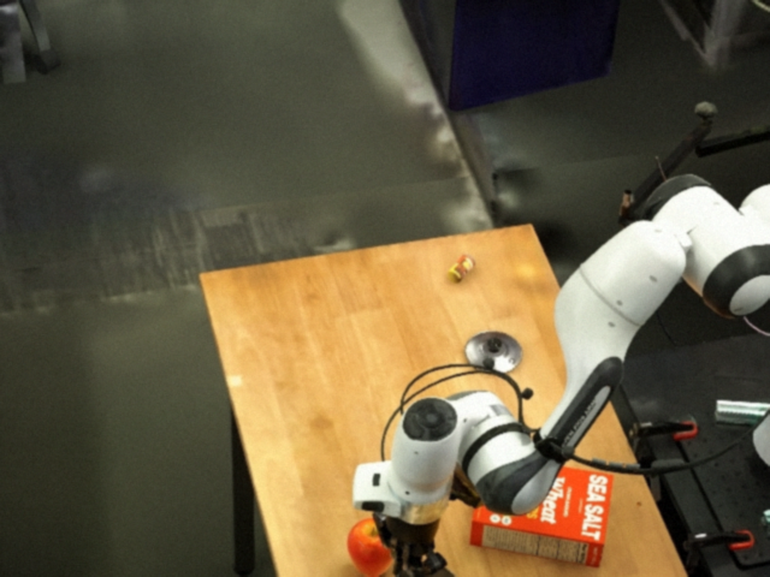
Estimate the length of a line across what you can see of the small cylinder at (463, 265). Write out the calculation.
Physical size ≈ 5.5 cm
Endpoints: (451, 280), (471, 257)
Size in the image = √((471 - 451)² + (280 - 257)²) = 30 px
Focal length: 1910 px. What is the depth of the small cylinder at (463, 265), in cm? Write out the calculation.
Depth = focal length · physical size / size in the image = 1910 · 5.5 / 30 = 350.2 cm
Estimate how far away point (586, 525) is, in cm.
283.0
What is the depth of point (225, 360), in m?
3.114
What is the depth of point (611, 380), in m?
2.446
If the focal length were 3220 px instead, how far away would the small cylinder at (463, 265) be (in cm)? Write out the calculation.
Depth = focal length · physical size / size in the image = 3220 · 5.5 / 30 = 590.3 cm
